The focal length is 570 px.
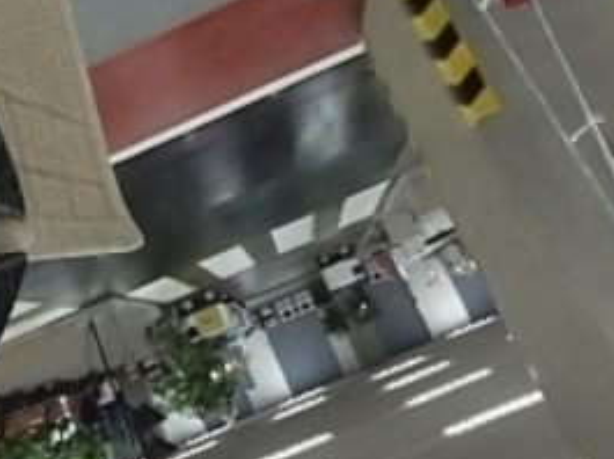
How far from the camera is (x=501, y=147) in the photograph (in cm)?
201.4

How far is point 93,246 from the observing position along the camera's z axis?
9.37 inches

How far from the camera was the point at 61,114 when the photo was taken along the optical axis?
0.828ft

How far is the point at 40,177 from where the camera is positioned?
0.224 meters

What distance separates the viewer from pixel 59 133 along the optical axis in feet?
0.808

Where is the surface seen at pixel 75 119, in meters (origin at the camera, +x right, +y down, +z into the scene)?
(-0.113, -0.053, 0.264)

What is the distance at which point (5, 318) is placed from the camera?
16.1cm

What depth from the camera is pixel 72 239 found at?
23.0 cm

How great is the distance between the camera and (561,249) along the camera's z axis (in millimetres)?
1953

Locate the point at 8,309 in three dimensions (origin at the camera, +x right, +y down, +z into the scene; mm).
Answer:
(-92, 25, 164)

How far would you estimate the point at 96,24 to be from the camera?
1878mm
